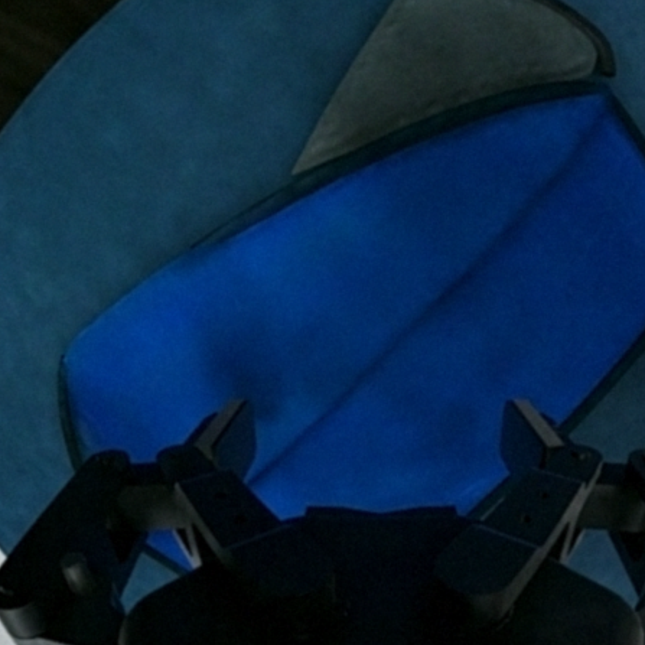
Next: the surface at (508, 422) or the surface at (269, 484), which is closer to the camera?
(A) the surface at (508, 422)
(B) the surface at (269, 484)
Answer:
(A)
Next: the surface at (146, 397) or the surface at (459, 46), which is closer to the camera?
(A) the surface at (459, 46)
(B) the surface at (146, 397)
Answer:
(A)
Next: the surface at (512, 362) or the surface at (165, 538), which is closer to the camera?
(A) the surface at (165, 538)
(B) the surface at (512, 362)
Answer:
(B)
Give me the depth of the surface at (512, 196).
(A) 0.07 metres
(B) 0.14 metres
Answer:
(B)
